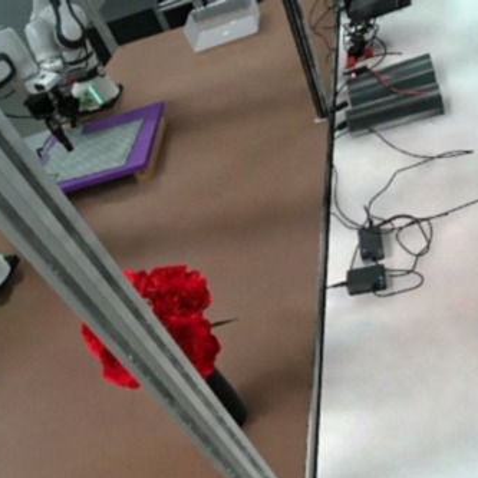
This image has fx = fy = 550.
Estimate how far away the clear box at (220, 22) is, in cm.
240.0
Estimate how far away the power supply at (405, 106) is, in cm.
149.8
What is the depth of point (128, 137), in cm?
187.9
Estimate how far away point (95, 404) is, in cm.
119.6
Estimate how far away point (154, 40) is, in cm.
274.2
